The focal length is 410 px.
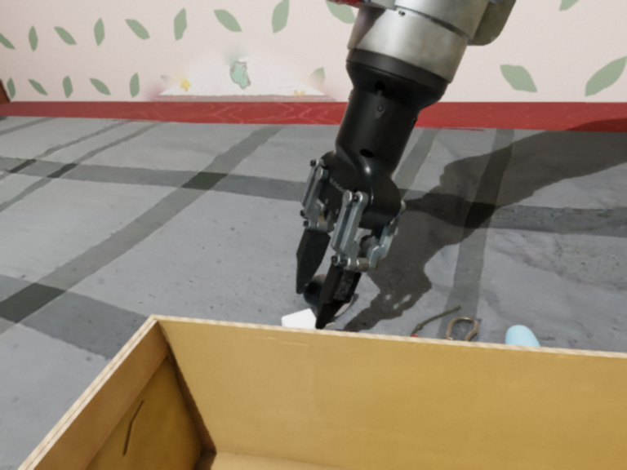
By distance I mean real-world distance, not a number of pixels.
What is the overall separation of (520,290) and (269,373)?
10.73 inches

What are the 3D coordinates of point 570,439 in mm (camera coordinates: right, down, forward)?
(131, 104, 207)

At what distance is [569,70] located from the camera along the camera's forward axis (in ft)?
2.743

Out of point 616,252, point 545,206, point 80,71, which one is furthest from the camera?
point 80,71

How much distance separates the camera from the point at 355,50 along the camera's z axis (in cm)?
25.6

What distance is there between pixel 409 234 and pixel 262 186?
0.812 ft

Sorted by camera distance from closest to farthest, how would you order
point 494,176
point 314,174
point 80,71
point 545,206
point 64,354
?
point 314,174
point 64,354
point 545,206
point 494,176
point 80,71

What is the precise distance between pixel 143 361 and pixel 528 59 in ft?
3.108

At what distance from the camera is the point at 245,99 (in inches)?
46.23

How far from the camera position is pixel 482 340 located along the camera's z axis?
0.342m

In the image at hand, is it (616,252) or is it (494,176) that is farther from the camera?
(494,176)

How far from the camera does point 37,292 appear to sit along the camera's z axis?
0.463m

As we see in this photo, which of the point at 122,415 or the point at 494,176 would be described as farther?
the point at 494,176

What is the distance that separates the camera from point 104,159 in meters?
0.791

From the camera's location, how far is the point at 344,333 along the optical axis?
20.4 cm

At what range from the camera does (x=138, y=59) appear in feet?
4.116

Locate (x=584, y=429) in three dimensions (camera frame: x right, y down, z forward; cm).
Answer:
(13.5, 9.7, 20.2)

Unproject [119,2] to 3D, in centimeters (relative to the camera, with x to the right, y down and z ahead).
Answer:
(-56.4, -67.9, 118.0)

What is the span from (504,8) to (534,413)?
246 mm

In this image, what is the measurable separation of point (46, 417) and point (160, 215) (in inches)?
12.88

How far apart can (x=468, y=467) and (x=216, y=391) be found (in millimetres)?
152

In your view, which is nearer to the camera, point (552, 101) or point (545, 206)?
point (545, 206)

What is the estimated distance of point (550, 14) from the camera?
803 millimetres
